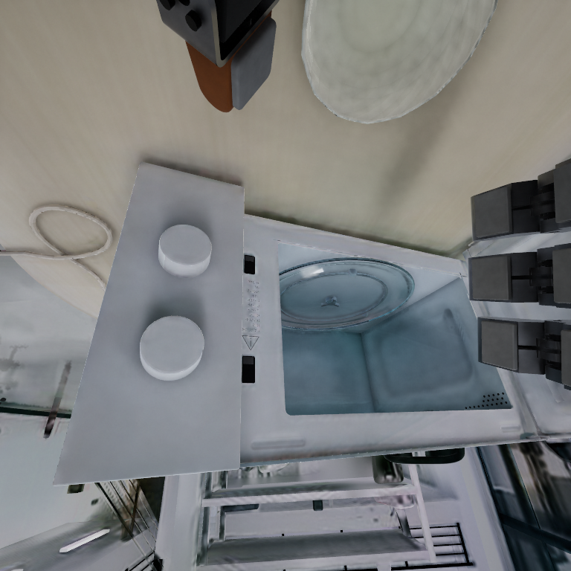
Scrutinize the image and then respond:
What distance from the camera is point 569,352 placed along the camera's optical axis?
0.435ft

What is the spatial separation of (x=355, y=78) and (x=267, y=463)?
0.282 metres

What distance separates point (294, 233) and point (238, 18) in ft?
0.811

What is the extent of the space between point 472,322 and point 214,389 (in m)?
0.357

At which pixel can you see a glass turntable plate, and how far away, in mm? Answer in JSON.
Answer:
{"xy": [312, 286], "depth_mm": 391}

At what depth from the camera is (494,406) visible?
13.53 inches

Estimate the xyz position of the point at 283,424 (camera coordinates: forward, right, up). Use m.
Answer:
(0.226, -0.001, -0.111)

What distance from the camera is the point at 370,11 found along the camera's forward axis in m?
0.178

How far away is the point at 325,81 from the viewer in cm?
19.2

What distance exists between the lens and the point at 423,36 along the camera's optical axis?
0.607ft

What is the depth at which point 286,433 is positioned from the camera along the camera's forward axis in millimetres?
224

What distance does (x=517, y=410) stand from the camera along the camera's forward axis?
324 millimetres

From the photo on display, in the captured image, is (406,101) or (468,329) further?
(468,329)

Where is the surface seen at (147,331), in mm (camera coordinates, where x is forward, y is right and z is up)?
(174, -84, -28)

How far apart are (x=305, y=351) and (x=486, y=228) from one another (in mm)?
420

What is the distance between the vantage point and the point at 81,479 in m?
0.146

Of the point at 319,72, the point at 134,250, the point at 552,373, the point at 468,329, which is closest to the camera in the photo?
the point at 552,373

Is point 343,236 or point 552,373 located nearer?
point 552,373

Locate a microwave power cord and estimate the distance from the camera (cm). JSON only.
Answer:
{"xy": [108, 230], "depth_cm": 34.2}
